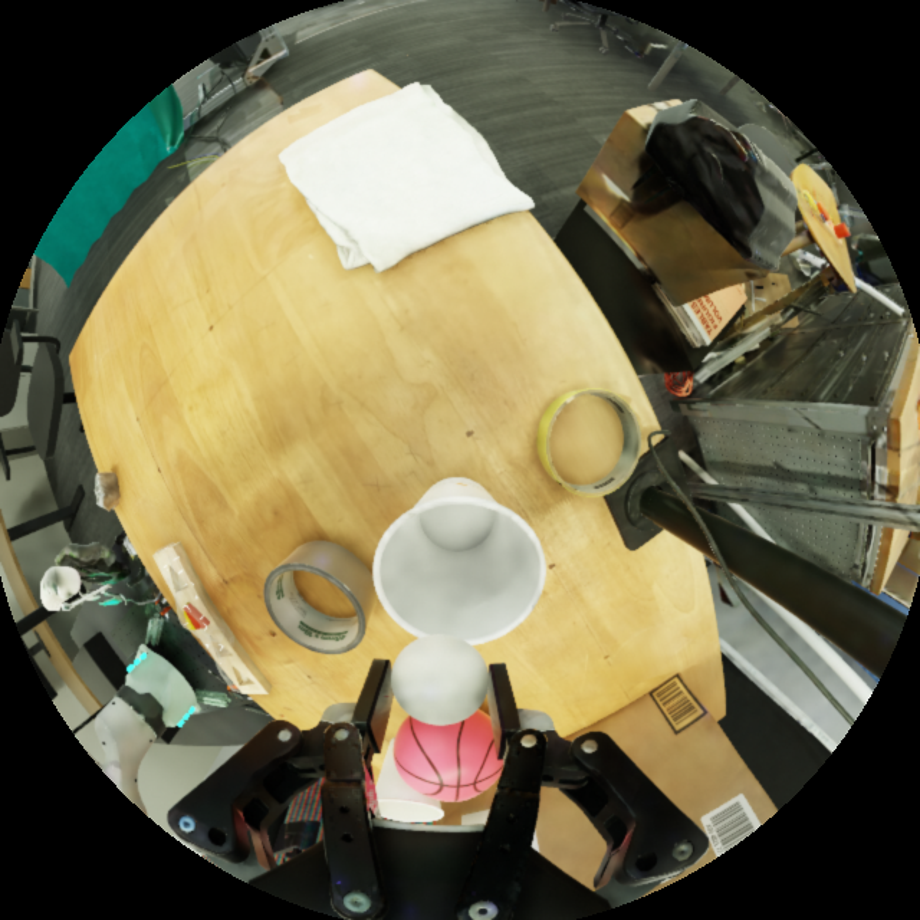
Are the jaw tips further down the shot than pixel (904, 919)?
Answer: No.
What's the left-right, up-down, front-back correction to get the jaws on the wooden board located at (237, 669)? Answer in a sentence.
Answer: In the tool frame, the wooden board located at (237, 669) is offset from the fingertips by 263mm to the left, 186mm down and 132mm forward.
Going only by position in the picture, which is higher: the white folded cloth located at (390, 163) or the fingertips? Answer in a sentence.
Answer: In the picture, the white folded cloth located at (390, 163) appears higher than the fingertips.
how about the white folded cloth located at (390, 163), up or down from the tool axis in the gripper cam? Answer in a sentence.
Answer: Pointing the TCP at the white folded cloth located at (390, 163) means moving it in the image up.
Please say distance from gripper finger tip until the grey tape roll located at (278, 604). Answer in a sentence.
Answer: The distance separating the grey tape roll located at (278, 604) from the fingertips is 191mm.
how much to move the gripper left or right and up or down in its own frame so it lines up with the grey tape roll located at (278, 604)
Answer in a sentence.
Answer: To line the gripper up with the grey tape roll located at (278, 604) in its own frame, it should move 149mm to the left and 50mm down.
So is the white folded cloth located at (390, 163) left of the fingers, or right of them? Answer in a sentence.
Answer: With respect to the fingers, the white folded cloth located at (390, 163) is located on the left.
